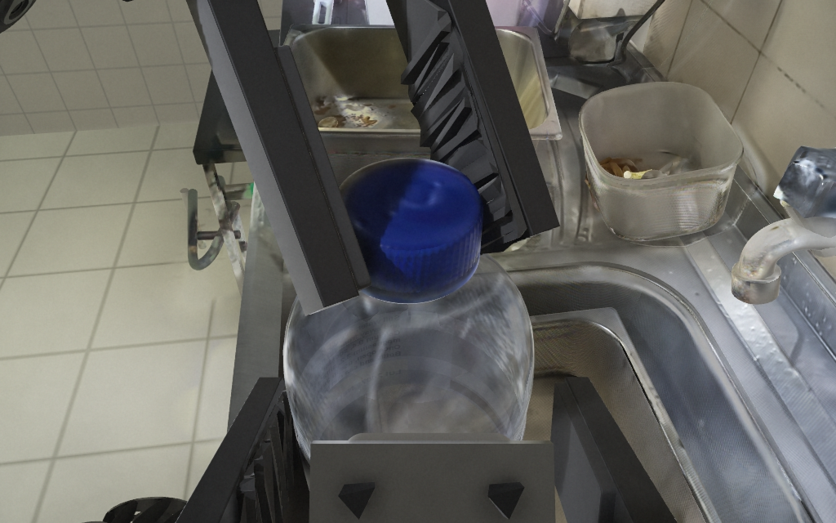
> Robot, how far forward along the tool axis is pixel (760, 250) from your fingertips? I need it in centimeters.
Looks like 11.6 cm.
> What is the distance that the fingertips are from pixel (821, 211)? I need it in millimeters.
Distance is 195 mm.
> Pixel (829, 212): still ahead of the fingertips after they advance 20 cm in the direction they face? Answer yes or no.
No.
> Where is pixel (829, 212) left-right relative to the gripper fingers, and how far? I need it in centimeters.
Roughly 16.8 cm to the right.
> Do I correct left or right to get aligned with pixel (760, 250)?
Right.
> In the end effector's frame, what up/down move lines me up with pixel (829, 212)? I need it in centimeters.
Shift 3.8 cm up.
